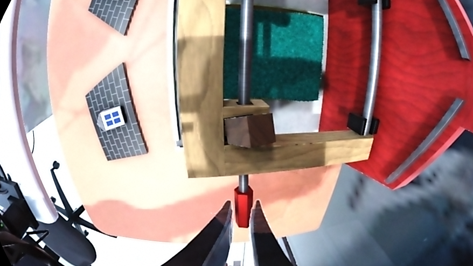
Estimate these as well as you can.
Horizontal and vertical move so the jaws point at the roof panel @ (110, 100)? Left: 17.6 cm, then up: 4.6 cm
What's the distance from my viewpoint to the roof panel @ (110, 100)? Approx. 18.4 cm
